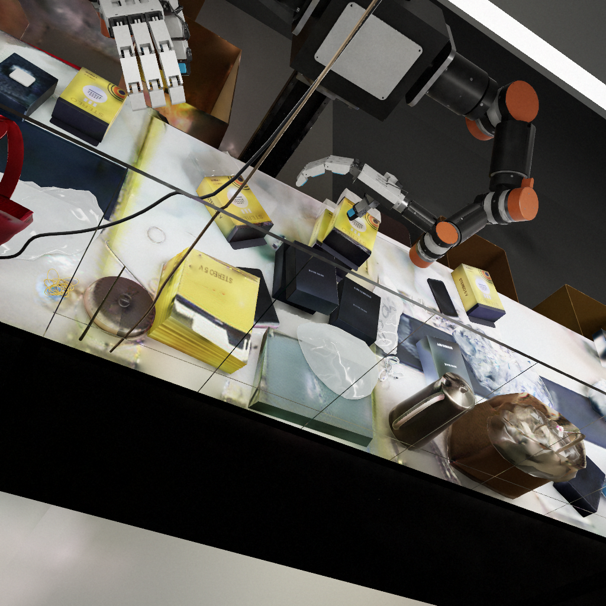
(1) camera to the surface at <74, 54> distance pls
(in m)
Solution: Approximately 2.97 m.
(2) Say which is more distant from the camera: the surface at <137, 476> or the surface at <328, 444>.
Solution: The surface at <137, 476>.
(3) distance camera the surface at <379, 65>
(in m)
Solution: Approximately 1.66 m.
(4) What's the depth to the surface at <262, 447>, in m?
Solution: Approximately 2.24 m.
(5) Which of these is closer to the viewer: the surface at <100, 70> or the surface at <88, 88>?
Solution: The surface at <88, 88>.
(6) Q: distance between the surface at <262, 447> and the surface at <379, 65>, in m?
Solution: Approximately 1.31 m.
